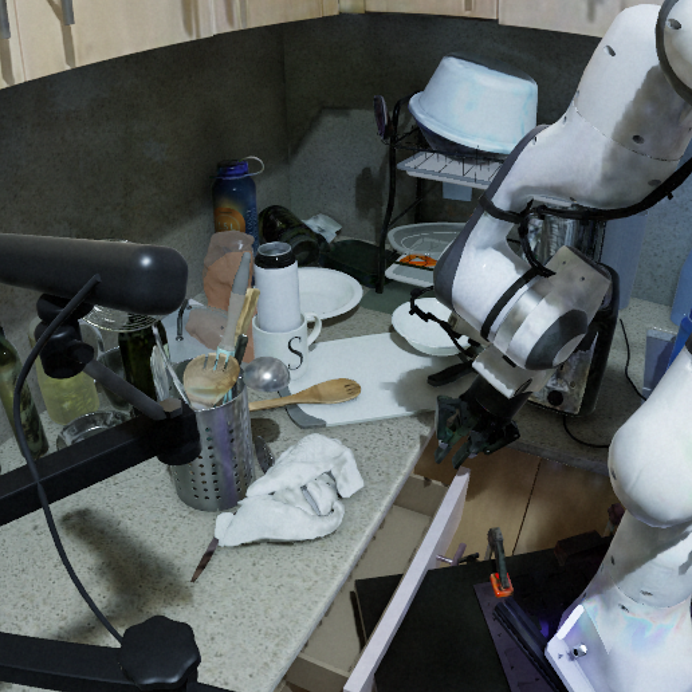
Input: Tell me how far into the scene the dish rack @ (420, 276) sits, measured from the camera. Measure in mm. Just the number.
Output: 1398
Input: I need to know: is pixel (315, 398) nearer the camera than pixel (502, 567) is? Answer yes or no.
Output: no
Input: If I'm looking through this camera, how far away is pixel (643, 175) in mm? Just the number.
Output: 489
Input: Compute the depth of pixel (201, 120) in camera coordinates. Measure in mm. Just the number.
Output: 1246
Input: Please give distance of pixel (570, 482) from the dish rack @ (420, 276). Measure in mm. Just the number.
Output: 575
Input: From the camera, how far is pixel (570, 482) in mm? Just the number.
Output: 1019
